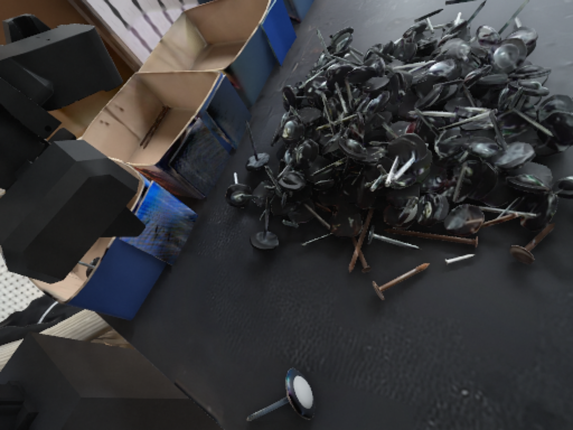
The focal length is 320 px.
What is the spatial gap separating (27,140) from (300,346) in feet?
0.725

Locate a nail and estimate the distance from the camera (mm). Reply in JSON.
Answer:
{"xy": [293, 379], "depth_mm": 223}

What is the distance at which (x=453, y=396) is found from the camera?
20.0cm

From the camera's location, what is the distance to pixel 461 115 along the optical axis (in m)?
0.258

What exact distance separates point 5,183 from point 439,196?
0.268 metres

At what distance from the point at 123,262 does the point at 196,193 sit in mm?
106

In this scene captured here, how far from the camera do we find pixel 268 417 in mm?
237

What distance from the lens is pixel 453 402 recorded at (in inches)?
7.82

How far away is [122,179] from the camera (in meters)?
0.148

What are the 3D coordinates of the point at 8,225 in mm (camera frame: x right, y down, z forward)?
(-115, 4, 133)

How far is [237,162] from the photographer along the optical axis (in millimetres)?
381

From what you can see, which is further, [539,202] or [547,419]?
[539,202]

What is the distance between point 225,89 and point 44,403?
37.9 cm

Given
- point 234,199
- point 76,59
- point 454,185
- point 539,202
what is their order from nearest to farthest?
point 76,59 → point 539,202 → point 454,185 → point 234,199

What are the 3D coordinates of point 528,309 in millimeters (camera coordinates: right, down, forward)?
(155, 60, 206)

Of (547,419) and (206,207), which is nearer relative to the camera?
(547,419)

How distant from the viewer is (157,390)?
0.418 meters

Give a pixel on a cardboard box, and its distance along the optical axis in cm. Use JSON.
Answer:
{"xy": [209, 132], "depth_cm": 35.2}

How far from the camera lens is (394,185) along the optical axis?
0.788ft
